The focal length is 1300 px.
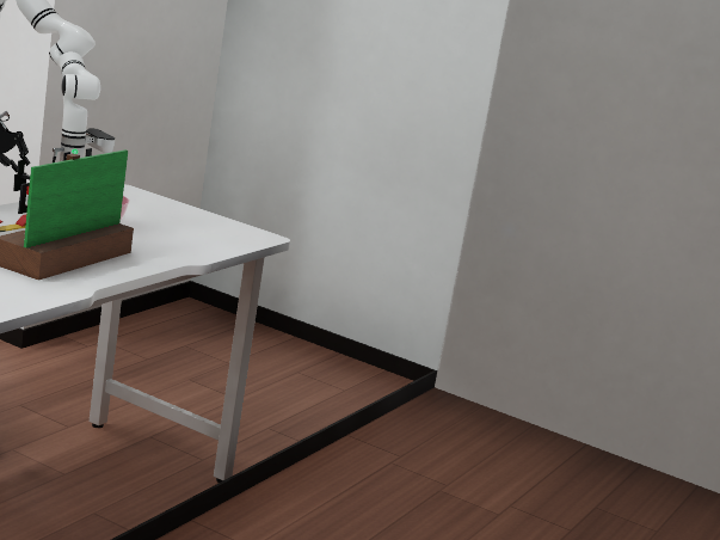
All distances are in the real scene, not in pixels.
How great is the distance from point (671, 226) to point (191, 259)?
5.499ft

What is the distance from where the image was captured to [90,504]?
3509mm

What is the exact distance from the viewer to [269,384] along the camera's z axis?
4483 mm

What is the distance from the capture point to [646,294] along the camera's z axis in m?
4.215

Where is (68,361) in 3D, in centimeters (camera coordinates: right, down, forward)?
(-97.3, 30.5, 439.8)

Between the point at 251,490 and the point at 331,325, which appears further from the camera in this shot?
the point at 331,325

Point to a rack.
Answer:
(74, 203)

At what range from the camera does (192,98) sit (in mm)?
4855

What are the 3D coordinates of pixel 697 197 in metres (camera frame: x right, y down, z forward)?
(1.070, -0.229, 4.070)

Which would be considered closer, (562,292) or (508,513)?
(508,513)

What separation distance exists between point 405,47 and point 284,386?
1.247 m

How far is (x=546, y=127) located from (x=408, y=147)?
0.529 metres

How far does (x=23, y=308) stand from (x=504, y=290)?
210.9 centimetres

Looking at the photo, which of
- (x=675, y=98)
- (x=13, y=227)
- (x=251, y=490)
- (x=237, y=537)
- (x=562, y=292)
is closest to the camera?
(x=13, y=227)

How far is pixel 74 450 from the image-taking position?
149.19 inches

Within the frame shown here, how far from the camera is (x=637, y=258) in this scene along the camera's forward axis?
421.0 centimetres

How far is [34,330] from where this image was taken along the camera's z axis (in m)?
4.464

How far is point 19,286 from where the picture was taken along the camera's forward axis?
287.3 centimetres
